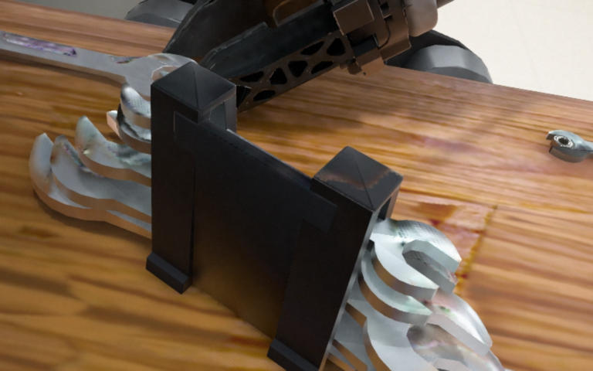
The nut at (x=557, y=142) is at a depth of twenty-seven centimetres.
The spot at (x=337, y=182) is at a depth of thirteen centimetres.
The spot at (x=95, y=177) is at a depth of nineteen centimetres.
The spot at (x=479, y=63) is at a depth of forty-eight centimetres.
